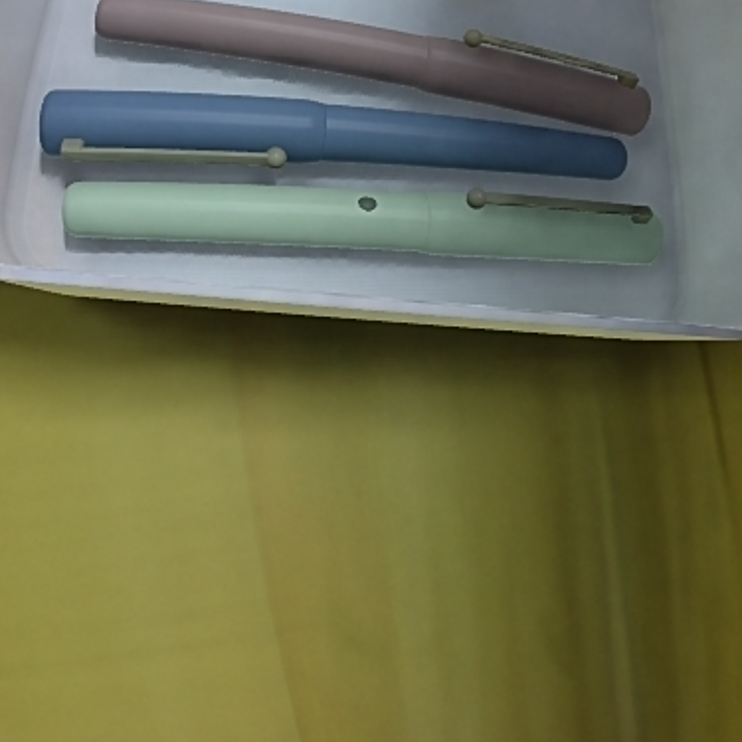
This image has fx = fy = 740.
1. To pick up the mint green fountain pen seen at [343, 224], how wide is it across? Tell me briefly.
Close to 1.2cm.
2. How far away does the pink fountain pen seen at [353, 46] sit from the point where this was shot? Tell me briefly.
15.9cm.
3. Compute the depth of the blue fountain pen seen at [357, 125] in camera coordinates. Tell me briefly.
It's roughly 15.5cm from the lens.
